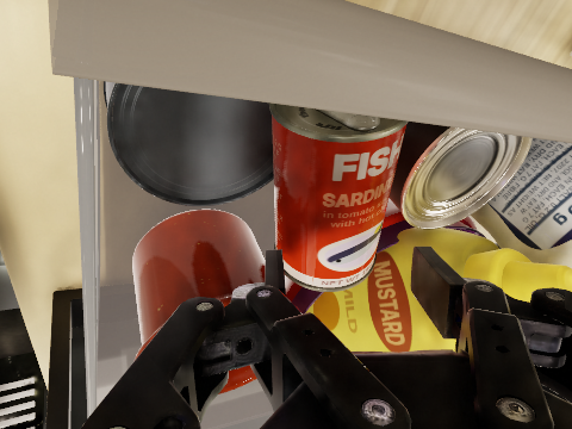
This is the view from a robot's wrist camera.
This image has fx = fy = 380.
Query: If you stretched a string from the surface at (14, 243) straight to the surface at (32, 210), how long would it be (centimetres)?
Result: approx 2.8cm
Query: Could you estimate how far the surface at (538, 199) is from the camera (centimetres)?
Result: Maybe 18.3cm.
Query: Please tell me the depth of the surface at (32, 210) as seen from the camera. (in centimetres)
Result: The camera is 20.4cm from the surface at (32, 210).
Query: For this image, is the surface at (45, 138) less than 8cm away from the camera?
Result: no
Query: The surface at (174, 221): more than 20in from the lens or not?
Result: no
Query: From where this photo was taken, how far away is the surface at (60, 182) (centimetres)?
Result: 19.9cm.
